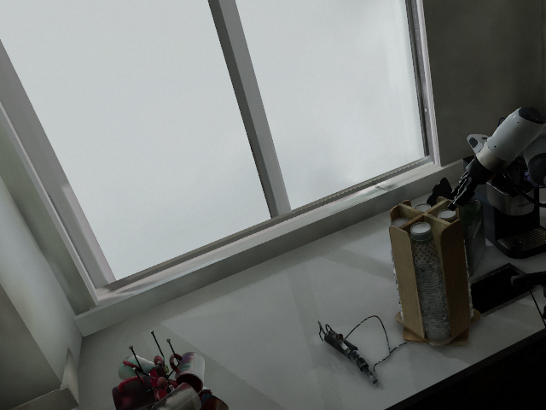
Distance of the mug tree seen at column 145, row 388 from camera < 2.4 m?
Yep.

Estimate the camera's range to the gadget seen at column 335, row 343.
The gadget seen at column 335, row 343 sits about 1.9 m away.

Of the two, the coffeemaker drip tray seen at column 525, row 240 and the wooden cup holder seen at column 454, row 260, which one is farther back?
The coffeemaker drip tray lies farther out.

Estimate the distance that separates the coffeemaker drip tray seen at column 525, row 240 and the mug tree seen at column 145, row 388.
Close to 1.6 m.

